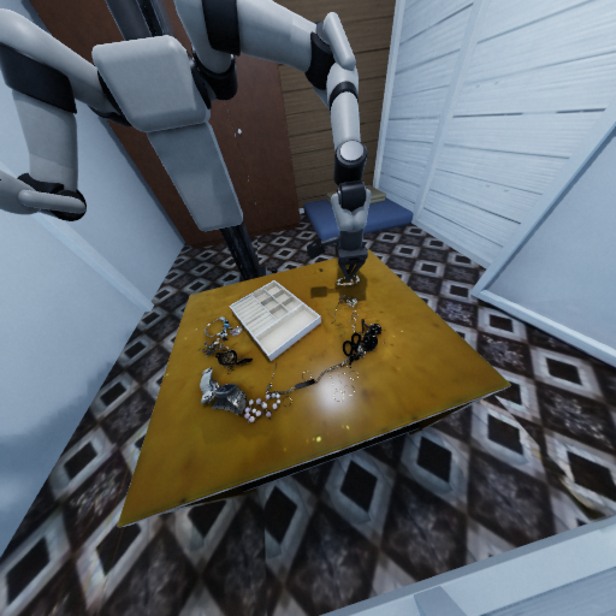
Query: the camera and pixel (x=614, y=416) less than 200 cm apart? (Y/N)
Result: Y
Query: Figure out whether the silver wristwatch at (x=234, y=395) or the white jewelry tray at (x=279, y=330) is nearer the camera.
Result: silver wristwatch
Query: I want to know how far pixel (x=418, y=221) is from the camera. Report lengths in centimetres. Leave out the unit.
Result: 175.6
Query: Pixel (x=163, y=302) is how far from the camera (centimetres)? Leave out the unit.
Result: 142.0
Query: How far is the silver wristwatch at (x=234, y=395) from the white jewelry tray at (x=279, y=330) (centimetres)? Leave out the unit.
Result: 17.3
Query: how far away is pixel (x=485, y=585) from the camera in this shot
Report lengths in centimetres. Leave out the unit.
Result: 43.4
